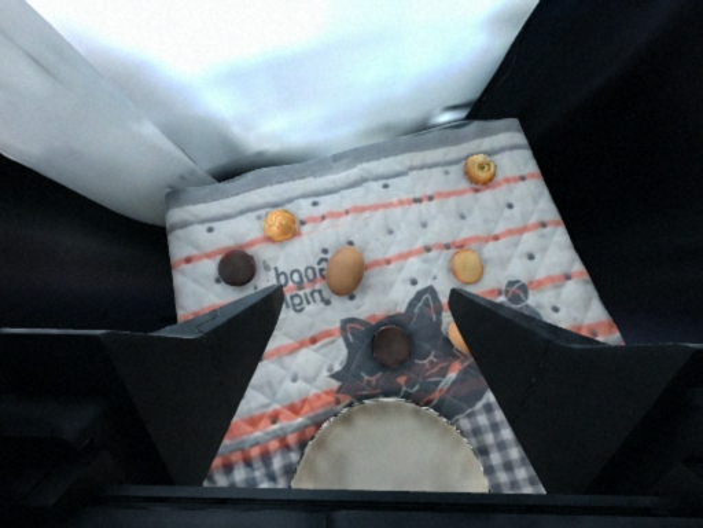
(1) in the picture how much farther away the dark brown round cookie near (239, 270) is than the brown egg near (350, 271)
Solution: The gap is 3.5 cm.
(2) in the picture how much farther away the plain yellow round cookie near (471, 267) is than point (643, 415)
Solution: The gap is 21.3 cm.
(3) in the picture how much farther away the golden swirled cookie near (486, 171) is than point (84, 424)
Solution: The gap is 23.8 cm.
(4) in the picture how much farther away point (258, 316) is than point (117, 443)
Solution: The gap is 4.3 cm.
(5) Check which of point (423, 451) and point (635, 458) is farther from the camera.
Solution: I'd go with point (423, 451).
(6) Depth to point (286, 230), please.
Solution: Maybe 26.5 cm.
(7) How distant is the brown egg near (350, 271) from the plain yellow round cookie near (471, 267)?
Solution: ~14.9 cm
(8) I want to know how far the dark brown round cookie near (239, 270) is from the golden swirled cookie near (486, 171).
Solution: It comes to 33.8 cm.
